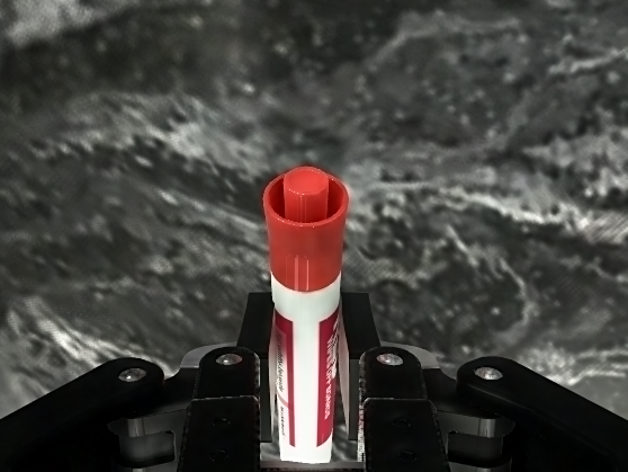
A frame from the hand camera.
the surface at (503, 391) depth (from camera) - 129mm
the surface at (70, 269) z-depth - 287mm
estimated depth of the surface at (32, 140) - 278mm
the surface at (191, 261) distance to camera - 266mm
